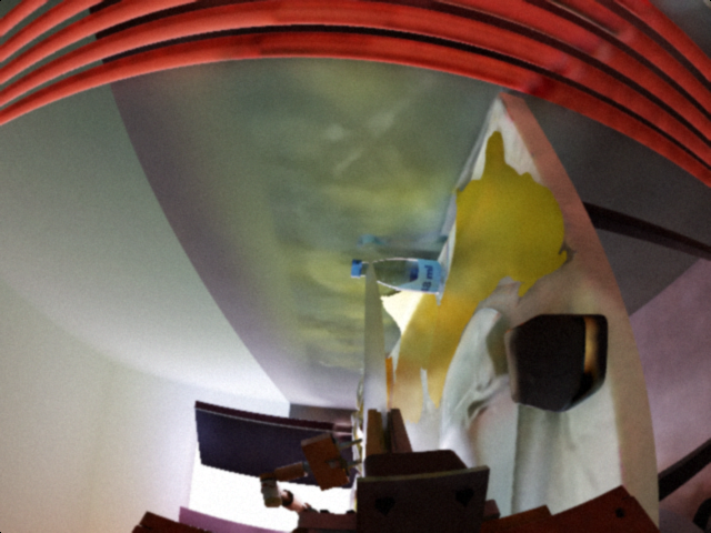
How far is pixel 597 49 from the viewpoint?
0.618ft

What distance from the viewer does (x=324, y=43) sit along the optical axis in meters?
0.236

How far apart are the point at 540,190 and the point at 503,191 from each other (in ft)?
0.245

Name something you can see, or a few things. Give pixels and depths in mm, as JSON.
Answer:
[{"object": "water bottle", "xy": [430, 271], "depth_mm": 494}, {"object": "black case", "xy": [559, 353], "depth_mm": 157}, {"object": "red poles", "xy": [197, 20], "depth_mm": 204}]

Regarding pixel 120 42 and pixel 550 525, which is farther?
pixel 120 42

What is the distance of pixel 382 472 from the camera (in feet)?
0.179

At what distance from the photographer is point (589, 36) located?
18.0 cm

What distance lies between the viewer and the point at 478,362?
28.6 cm

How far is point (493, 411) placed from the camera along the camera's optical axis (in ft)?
0.781

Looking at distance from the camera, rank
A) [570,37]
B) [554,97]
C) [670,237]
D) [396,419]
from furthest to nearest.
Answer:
[670,237] → [554,97] → [570,37] → [396,419]

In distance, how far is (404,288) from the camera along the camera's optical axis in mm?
502

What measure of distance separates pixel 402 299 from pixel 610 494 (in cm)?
60.3

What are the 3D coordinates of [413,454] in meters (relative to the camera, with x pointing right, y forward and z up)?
(0.014, 0.063, -0.045)

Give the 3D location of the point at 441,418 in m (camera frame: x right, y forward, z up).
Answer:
(0.134, 0.424, -0.237)

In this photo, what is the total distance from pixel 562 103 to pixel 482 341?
28.3 cm

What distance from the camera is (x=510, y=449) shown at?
21.2 cm

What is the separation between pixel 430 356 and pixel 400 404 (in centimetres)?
30.1

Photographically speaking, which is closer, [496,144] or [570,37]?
[570,37]
